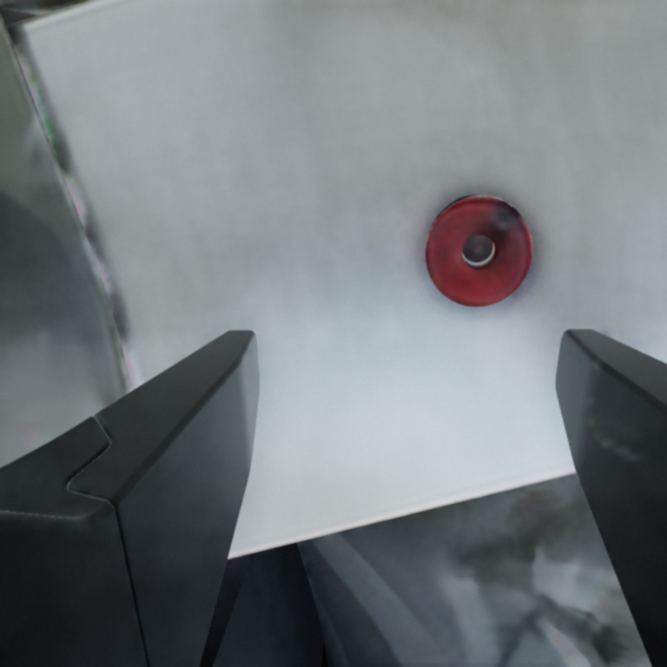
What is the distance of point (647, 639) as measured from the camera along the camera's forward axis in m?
0.083

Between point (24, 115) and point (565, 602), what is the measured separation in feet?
0.893

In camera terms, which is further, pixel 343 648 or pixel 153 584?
pixel 343 648

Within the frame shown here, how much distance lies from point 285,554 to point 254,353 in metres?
0.452

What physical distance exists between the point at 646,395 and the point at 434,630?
0.321 metres

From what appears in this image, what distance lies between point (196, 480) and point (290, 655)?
42.6cm

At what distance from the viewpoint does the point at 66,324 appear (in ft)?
0.472

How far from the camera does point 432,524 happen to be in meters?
0.353

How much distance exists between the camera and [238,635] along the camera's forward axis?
1.177 ft

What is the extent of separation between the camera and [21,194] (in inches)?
5.58

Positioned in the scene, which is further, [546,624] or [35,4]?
[546,624]

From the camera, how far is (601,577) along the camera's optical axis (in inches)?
11.66

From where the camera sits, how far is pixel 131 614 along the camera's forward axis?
0.063 m

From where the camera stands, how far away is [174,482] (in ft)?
0.235

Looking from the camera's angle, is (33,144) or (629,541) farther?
(33,144)

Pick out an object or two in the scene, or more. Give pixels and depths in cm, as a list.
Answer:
- red thread spool [511,238]: 13.5 cm

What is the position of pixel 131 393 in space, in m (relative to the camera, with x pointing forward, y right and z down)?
(0.082, -0.023, 0.007)

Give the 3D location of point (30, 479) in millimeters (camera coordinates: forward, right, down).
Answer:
(62, -26, 13)
